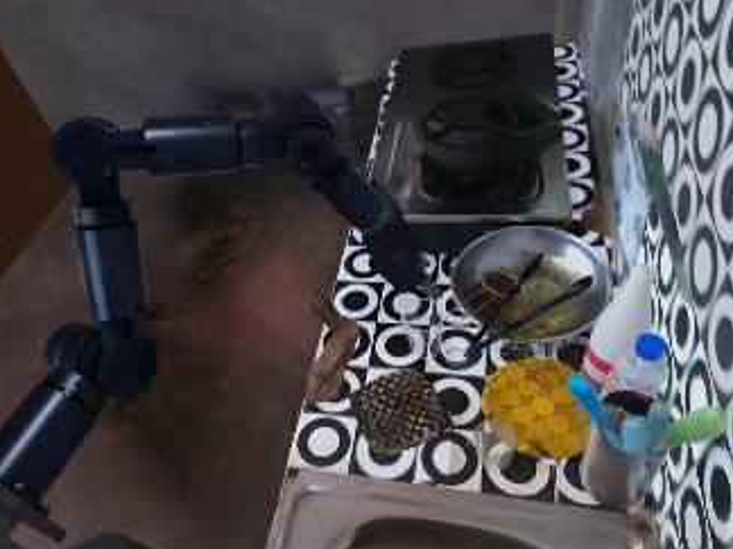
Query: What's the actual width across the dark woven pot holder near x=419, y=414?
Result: 14.0 cm.
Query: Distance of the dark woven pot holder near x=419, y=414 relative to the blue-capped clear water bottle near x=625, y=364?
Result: 32.2 cm.
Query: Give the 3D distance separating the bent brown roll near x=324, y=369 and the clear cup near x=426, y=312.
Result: 20.1 cm.
